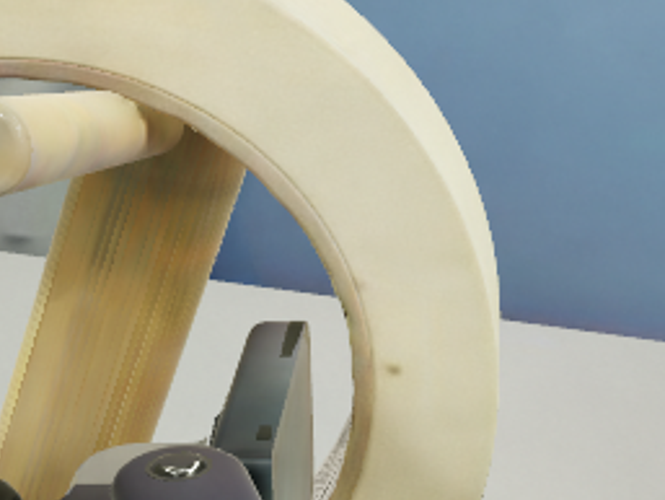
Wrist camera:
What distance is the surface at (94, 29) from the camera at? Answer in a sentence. The camera depth at the surface at (94, 29) is 209 mm.
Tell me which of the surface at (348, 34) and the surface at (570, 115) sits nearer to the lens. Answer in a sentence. The nearer to the camera, of the surface at (348, 34) and the surface at (570, 115), is the surface at (348, 34).
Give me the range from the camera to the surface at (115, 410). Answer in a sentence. In this image, the depth of the surface at (115, 410) is roughly 264 mm.
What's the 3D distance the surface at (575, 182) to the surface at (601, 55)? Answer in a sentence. The surface at (575, 182) and the surface at (601, 55) are 84 mm apart.
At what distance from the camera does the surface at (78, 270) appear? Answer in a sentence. Relative to the camera, the surface at (78, 270) sits at a depth of 255 mm.
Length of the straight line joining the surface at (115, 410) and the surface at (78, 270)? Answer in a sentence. The distance from the surface at (115, 410) to the surface at (78, 270) is 23 mm.
